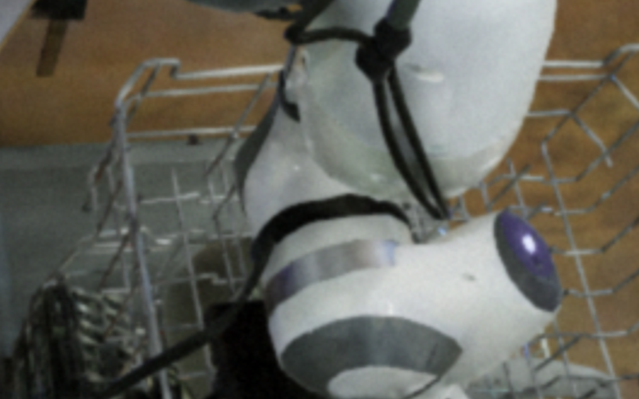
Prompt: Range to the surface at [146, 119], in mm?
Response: 2002mm

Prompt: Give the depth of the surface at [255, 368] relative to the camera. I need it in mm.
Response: 999mm

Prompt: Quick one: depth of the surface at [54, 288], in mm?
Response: 1403mm

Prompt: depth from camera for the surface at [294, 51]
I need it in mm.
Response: 832mm

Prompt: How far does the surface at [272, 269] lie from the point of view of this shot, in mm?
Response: 920mm

